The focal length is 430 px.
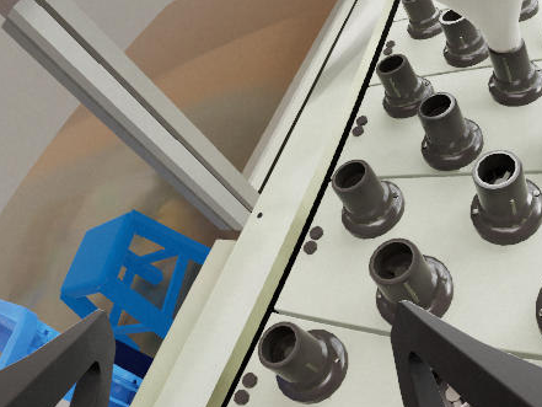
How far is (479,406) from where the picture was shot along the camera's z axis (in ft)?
0.224

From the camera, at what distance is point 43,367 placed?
7.0 centimetres

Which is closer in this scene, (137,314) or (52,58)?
(52,58)

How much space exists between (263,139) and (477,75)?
10.53 inches

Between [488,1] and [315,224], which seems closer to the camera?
[488,1]

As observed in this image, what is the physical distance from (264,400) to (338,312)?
0.300 feet

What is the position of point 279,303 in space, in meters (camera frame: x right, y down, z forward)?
(0.008, 0.088, 0.371)

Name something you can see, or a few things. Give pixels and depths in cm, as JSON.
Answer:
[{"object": "blue stool", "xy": [95, 253], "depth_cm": 135.1}]

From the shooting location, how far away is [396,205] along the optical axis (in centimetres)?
34.9

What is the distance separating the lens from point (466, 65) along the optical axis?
0.413m

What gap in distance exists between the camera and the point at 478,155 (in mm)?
339

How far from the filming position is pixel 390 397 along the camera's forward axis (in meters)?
0.259

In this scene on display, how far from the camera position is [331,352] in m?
0.294

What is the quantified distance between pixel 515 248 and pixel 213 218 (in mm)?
308

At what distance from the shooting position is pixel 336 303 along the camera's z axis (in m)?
0.336

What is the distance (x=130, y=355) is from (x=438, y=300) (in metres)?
0.789

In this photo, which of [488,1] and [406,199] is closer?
[488,1]

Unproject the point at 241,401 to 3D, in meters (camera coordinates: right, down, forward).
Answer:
(-0.022, 0.161, 0.320)
